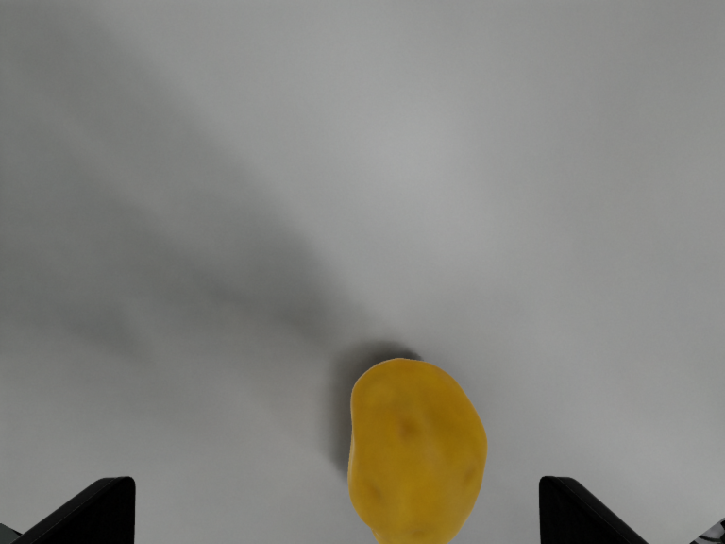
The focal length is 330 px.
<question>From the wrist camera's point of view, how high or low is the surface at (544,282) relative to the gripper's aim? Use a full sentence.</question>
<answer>In the end effector frame, the vertical misalignment between the approach axis and the surface at (544,282) is 0.053 m up.</answer>
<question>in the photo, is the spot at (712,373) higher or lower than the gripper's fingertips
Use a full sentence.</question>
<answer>In the photo, the spot at (712,373) appears higher than the gripper's fingertips.</answer>
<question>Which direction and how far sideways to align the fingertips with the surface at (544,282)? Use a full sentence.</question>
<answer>Seen from the wrist camera, the surface at (544,282) is offset from the fingertips by 0.104 m right.</answer>
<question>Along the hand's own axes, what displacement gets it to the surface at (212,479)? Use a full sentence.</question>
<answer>In the gripper's frame, the offset from the fingertips to the surface at (212,479) is 0.076 m left, 0.054 m down and 0.098 m forward.</answer>
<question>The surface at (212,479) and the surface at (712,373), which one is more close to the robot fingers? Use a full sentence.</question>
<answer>Of the surface at (212,479) and the surface at (712,373), the manipulator's fingertips sit nearer to the surface at (212,479).</answer>
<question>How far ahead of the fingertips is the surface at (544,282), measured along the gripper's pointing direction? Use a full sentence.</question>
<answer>Only counting the approach direction, the surface at (544,282) is forward of the fingertip plane by 0.092 m.</answer>
